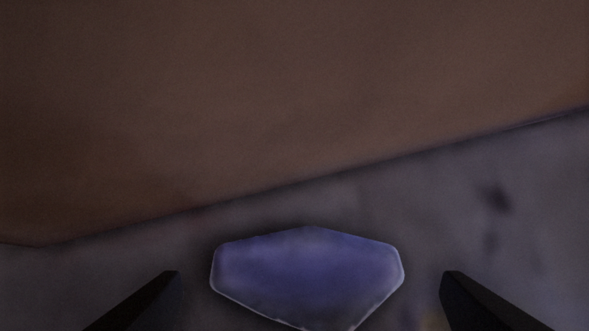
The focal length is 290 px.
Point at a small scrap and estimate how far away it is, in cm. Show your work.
Position in the image: (336, 276)
Edges: (214, 254), (387, 297)
Apparent span = sqrt((387 - 214)**2 + (297 - 254)**2) = 178 px
True span ~ 6.1 cm
Depth = focal length * true span / apparent span = 290 * 6.1 / 178 = 9.9 cm
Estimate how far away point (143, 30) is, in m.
0.039
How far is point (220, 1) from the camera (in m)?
0.038
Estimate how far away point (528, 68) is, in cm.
7.9
